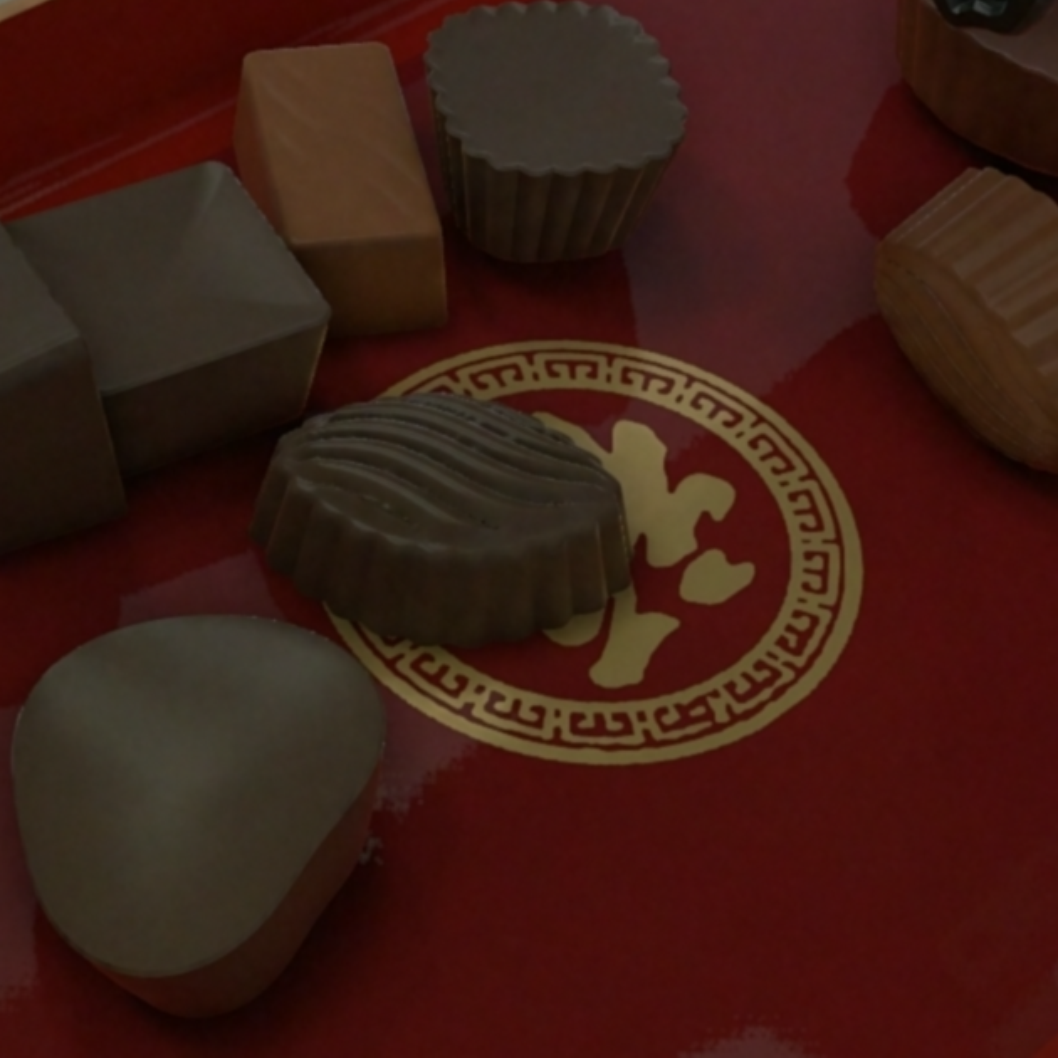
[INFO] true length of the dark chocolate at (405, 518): 0.04 meters
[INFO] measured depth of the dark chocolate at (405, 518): 0.23 meters
